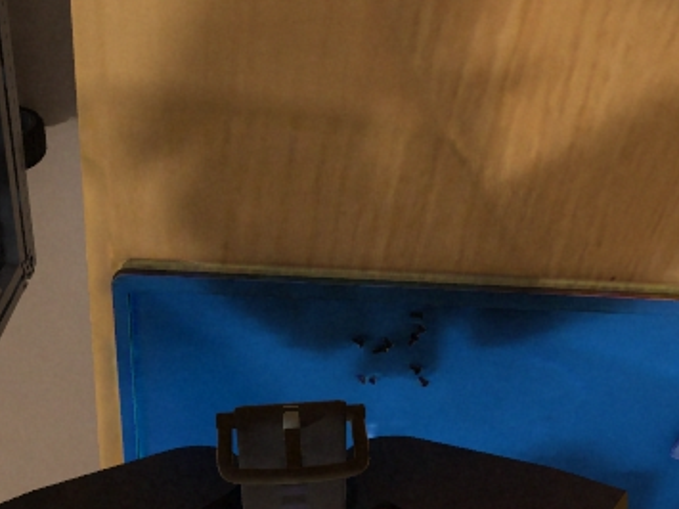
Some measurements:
Comparing the surface at [599, 358] with the black strap near [299, 471], the nearer to the camera is the black strap near [299, 471].
Judging by eye, the surface at [624, 169] is 17 centimetres from the camera.
Of the pair the surface at [505, 351] and the surface at [175, 138], the one farther out is the surface at [505, 351].
Between the surface at [341, 240] and the surface at [668, 454], the one that lies farther from the camera is the surface at [668, 454].
Along the camera's viewing axis, the surface at [108, 351] is 19 centimetres out.
The black strap near [299, 471] lies at a distance from the surface at [624, 169] of about 11 centimetres.
